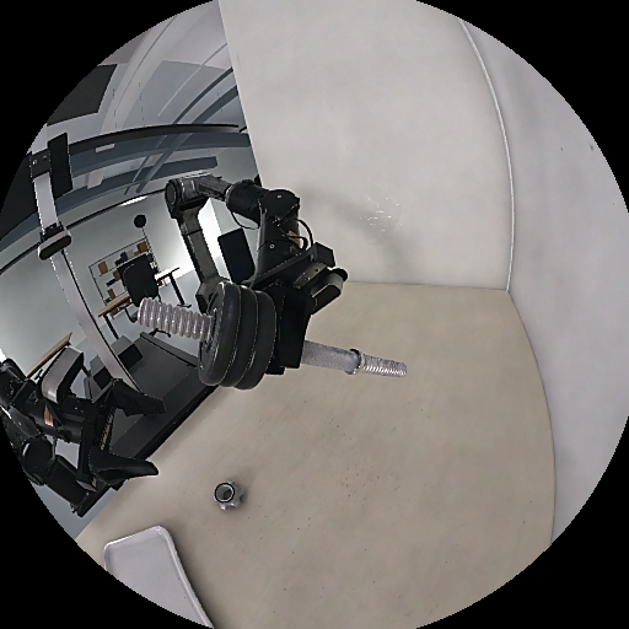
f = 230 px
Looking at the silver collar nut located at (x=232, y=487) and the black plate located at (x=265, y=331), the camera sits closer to the black plate.
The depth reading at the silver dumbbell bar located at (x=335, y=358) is 25 cm.
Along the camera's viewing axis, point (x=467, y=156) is 43 cm out.
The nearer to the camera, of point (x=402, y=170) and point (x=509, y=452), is point (x=509, y=452).
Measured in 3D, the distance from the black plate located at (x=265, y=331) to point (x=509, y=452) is 38 cm.
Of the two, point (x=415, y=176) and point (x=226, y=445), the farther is point (x=415, y=176).
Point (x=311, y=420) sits 38 cm from the camera.
